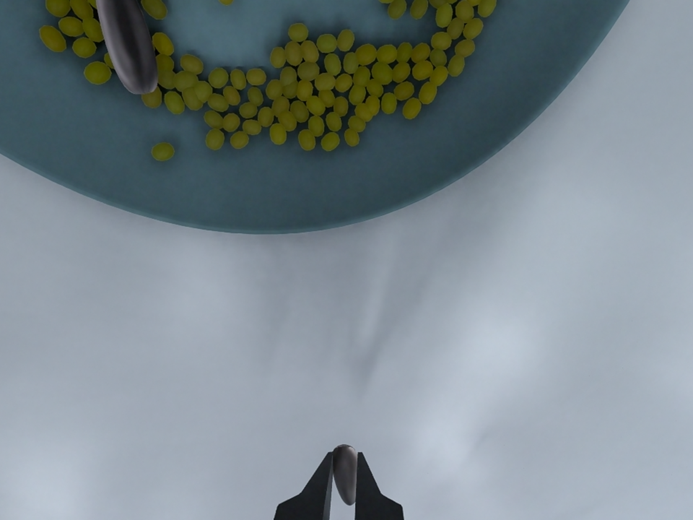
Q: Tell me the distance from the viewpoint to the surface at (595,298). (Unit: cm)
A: 15.8
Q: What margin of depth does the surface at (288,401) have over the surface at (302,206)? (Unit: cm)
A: 6.5
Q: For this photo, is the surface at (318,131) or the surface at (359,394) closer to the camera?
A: surface at (318,131)
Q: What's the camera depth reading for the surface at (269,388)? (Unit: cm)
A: 16.4
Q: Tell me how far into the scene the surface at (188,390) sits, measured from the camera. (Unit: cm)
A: 15.9
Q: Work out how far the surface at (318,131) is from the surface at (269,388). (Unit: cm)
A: 11.2
